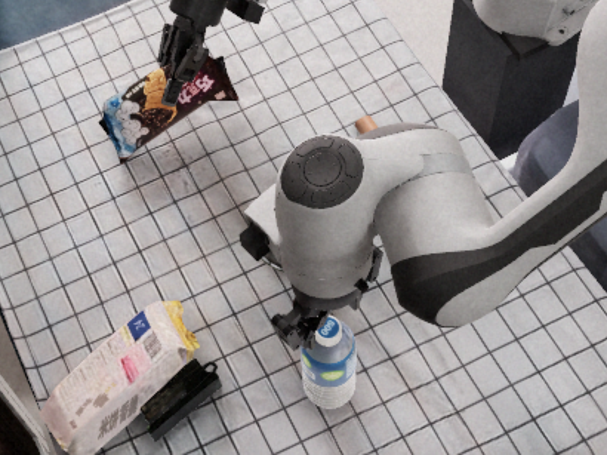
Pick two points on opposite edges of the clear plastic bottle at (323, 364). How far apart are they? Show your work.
Actual size ≈ 6.3 cm
Edges: (302, 364), (356, 364)
Apparent size = 356 - 302 = 54 px
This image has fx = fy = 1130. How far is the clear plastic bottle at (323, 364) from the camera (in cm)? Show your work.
Depth = focal length * actual size / apparent size = 1130 * 6.3 / 54 = 131.8 cm
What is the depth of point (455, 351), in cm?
142.7
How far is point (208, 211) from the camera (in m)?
1.58
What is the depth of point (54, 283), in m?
1.55
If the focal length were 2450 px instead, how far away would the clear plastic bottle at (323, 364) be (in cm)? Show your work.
Depth = focal length * actual size / apparent size = 2450 * 6.3 / 54 = 285.8 cm
